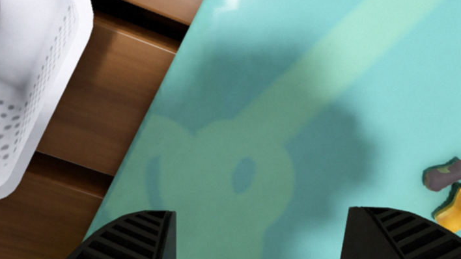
Q: fingertips to pixel <138, 51>, full move in tool frame pls
Use centimetres.
A: left by 4.0, up by 2.9 and forward by 6.8
Q: Is the small dark oblong scrap rightward of where the gripper currently is?
A: Yes
Q: Robot, how far forward along the tool axis is the small dark oblong scrap from your fingertips (centimetres)?
A: 5.9
Q: In which direction and by how much should the end effector translate sideways to align with pixel <220, 172> (centimetres)?
A: left by 0.8
Q: How far is pixel <271, 77> laterally from where the fingertips are (centimetres)?
A: right by 1.2
Q: Along the approach vector, what's the offset from the TCP to pixel <220, 172> (centimetres)?
A: 6.4
